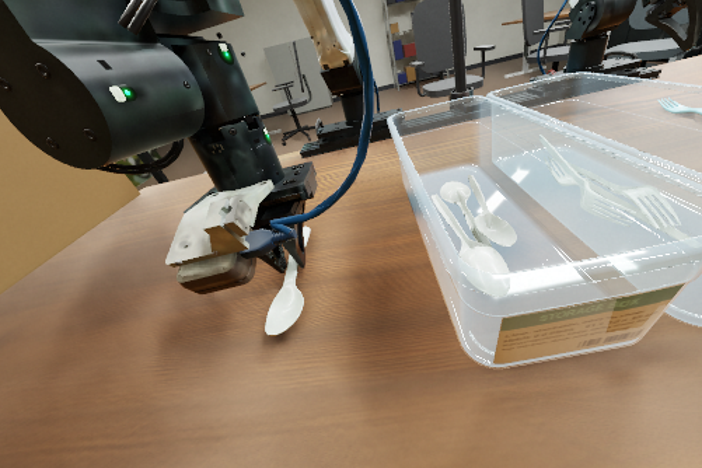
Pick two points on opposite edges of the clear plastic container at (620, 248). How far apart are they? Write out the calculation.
Physical size ≈ 15.5 cm
Edge pixels: (565, 128), (617, 347)
Apparent size = √((617 - 565)² + (347 - 128)²) = 225 px
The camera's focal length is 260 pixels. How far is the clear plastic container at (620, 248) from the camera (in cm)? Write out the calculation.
Distance from the camera = focal length × physical size / apparent size = 260 × 15.5 / 225 = 17.9 cm
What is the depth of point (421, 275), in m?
0.247
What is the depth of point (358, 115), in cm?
56.0
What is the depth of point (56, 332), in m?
0.286
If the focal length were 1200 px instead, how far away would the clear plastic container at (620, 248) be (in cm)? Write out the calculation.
Distance from the camera = focal length × physical size / apparent size = 1200 × 15.5 / 225 = 82.7 cm
